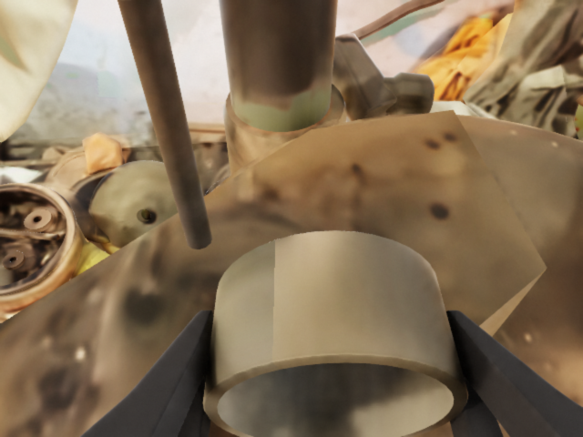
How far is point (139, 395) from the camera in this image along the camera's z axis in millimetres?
73

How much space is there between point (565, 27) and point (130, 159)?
83.1 cm

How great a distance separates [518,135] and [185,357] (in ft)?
0.988

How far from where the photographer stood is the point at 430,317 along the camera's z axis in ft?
0.286

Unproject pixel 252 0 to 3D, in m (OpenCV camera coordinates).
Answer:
(-0.025, -0.140, 0.283)

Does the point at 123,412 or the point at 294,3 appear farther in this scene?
the point at 294,3

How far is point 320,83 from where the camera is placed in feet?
1.123

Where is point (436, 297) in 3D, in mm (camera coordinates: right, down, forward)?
(31, 17, 95)

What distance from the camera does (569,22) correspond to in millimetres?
568

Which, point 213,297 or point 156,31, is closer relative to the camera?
point 156,31

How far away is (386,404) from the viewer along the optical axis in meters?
0.115

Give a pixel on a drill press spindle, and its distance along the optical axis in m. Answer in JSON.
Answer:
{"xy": [173, 120], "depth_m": 0.072}

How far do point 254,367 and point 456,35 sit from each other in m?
0.825

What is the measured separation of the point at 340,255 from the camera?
0.292 feet

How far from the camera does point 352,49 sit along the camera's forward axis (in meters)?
0.396

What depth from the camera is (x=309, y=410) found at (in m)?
0.120

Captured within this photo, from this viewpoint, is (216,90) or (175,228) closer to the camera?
(175,228)

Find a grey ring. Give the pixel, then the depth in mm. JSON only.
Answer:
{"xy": [333, 332], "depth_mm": 78}
